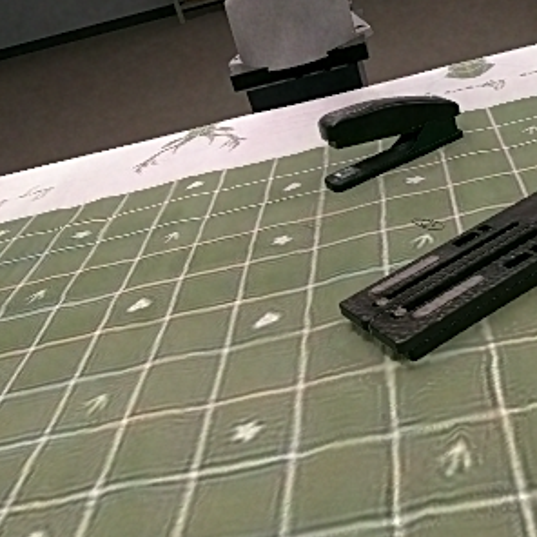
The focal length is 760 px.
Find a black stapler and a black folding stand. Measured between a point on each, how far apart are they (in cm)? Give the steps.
Black stapler: pixel (341, 127), depth ≈ 57.2 cm
Black folding stand: pixel (410, 325), depth ≈ 38.7 cm
Offset in the image plane ≈ 14.3 cm
Depth offset = 57.2 − 38.7 = 18.5 cm
Distance = √(offset in the image plane² + depth offset²) = √(14.3² + 18.5²) = 23.4 cm
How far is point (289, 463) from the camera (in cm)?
34.6
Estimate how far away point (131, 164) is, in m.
0.786
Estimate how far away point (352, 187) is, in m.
0.595
